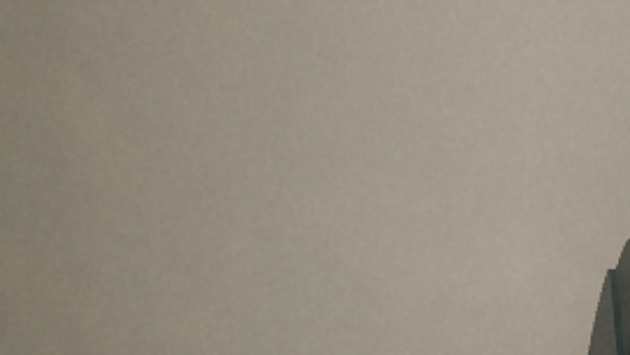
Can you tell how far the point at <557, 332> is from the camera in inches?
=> about 36.8 inches
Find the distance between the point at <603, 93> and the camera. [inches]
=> about 35.2 inches
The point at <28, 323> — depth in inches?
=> about 38.1 inches
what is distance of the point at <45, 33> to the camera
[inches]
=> about 36.1 inches
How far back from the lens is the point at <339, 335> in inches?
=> about 37.4 inches
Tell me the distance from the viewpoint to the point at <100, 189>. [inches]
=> about 37.0 inches
